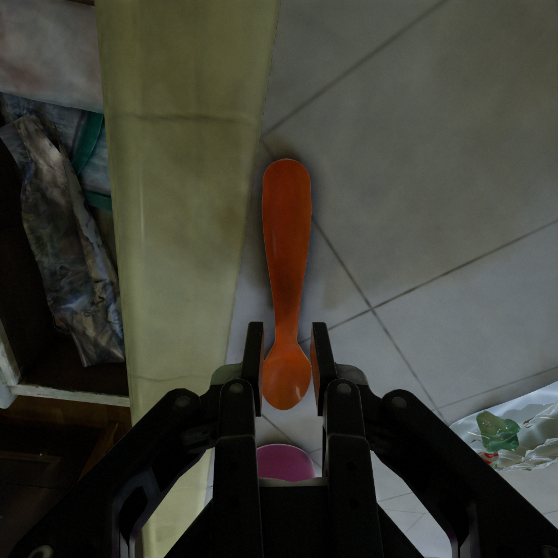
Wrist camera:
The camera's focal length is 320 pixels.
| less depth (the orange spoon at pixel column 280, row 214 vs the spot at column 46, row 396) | orange spoon at pixel column 280, row 214 |
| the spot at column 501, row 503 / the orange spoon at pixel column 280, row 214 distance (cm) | 12 |
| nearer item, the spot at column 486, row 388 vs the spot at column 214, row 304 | spot at column 214, row 304 |
